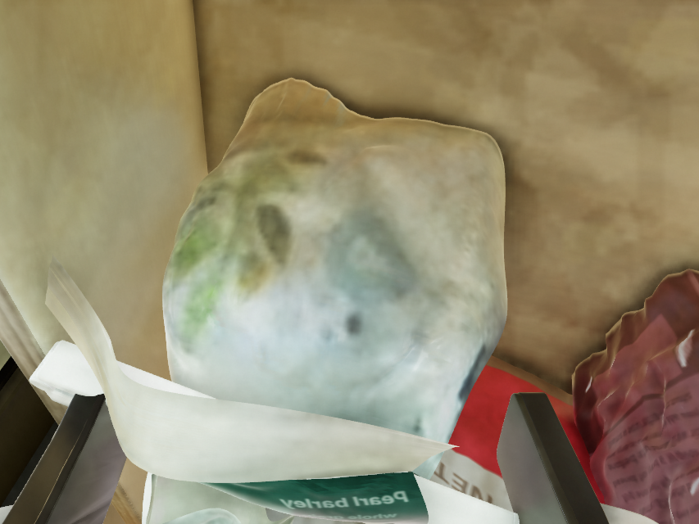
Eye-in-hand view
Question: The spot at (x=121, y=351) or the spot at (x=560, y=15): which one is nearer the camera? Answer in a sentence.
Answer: The spot at (x=560, y=15) is nearer the lens.

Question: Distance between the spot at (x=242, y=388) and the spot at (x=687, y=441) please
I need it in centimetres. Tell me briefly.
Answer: About 12 centimetres.

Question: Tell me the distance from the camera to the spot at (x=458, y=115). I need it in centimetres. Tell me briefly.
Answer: 15 centimetres from the camera.

